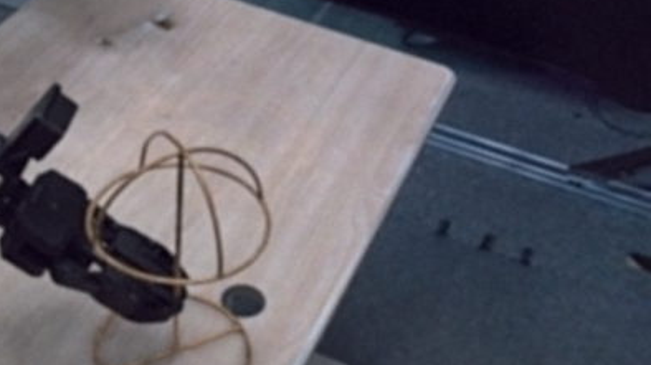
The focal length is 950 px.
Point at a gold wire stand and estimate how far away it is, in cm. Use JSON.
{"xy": [124, 184], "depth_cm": 76.2}
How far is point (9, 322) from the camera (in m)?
0.960
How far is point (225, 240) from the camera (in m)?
1.067
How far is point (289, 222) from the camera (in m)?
1.095
